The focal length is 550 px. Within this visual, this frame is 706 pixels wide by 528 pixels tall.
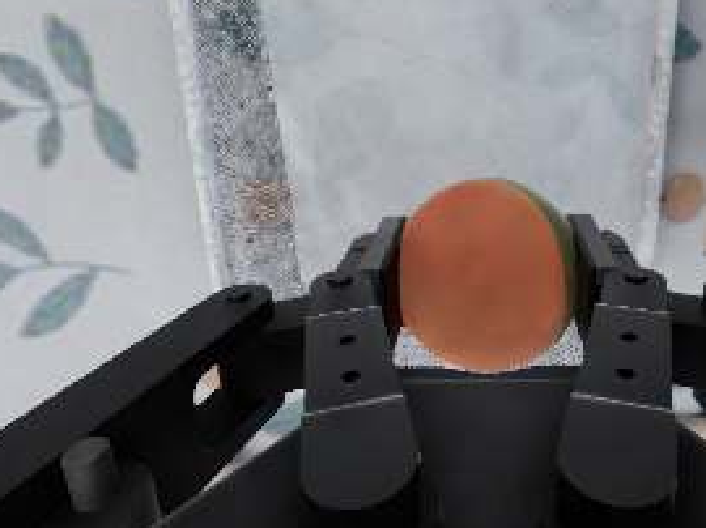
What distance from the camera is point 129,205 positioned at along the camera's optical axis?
0.242m

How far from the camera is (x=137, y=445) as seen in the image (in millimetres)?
94

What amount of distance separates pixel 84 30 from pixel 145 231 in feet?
0.253

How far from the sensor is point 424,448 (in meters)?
0.074

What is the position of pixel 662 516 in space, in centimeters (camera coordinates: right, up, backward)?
(3.1, -2.4, -5.1)

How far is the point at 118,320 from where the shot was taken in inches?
10.51

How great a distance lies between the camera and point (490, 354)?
5.07 inches

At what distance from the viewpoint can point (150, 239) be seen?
0.247m

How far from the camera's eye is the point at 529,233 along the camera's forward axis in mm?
122

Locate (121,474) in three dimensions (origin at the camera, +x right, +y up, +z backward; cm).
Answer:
(-2.8, -2.6, -9.0)

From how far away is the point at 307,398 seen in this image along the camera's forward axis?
0.253ft

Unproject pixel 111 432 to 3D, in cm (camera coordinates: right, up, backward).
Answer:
(-2.9, -2.1, -9.0)

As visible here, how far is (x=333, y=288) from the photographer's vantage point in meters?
0.115
